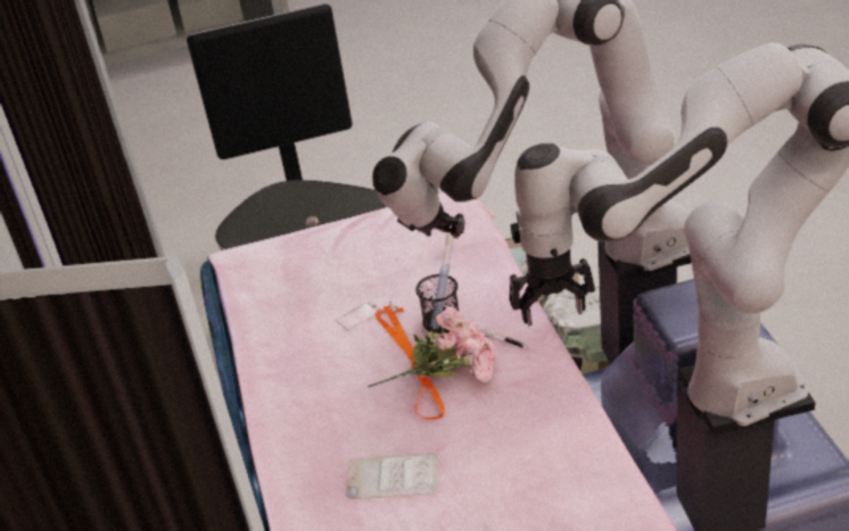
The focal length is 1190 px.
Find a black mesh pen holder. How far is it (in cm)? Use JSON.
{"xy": [430, 299], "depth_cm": 249.6}
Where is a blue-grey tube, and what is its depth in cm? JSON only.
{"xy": [439, 288], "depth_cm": 253.9}
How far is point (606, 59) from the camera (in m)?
2.343
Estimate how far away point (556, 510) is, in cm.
213.2
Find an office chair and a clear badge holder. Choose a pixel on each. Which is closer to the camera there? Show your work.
Office chair: pixel (279, 64), depth ≈ 341.9 cm
Clear badge holder: pixel (352, 316), depth ≈ 263.2 cm
Comparison: 263.2 < 341.9
Answer: clear badge holder
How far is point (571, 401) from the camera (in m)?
2.344
